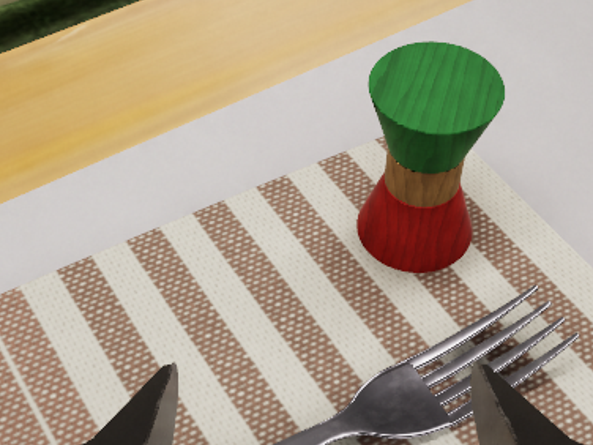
Input: The surface at x=231, y=311 is how far from the camera in inches?
Output: 10.8 inches
Input: Answer this for the image: the surface at x=2, y=436 closer to the camera than the surface at x=238, y=52? Return a boolean.
Output: true
Input: Need the farther of the surface at x=544, y=351 and the surface at x=283, y=182 from the camera.
Output: the surface at x=283, y=182
Input: how far apart the hourglass-shaped block at x=456, y=84 and the surface at x=238, y=52
I need it in inches.
Output: 5.9 inches
Input: Which has more distance from the camera: the surface at x=130, y=403 or the surface at x=524, y=275?
Output: the surface at x=524, y=275
Input: Give me the range from the camera to the hourglass-shaped block at x=456, y=84. I need it in inches.
Output: 9.9 inches
